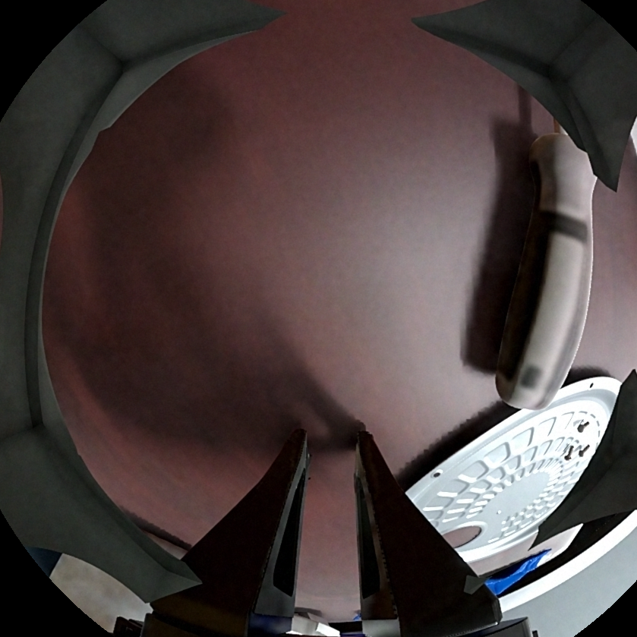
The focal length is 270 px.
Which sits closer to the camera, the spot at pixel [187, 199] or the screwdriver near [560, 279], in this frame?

the screwdriver near [560, 279]

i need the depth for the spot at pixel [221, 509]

12.5 cm

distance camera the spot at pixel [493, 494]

11.0 cm

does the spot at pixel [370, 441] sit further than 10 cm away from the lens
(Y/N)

N

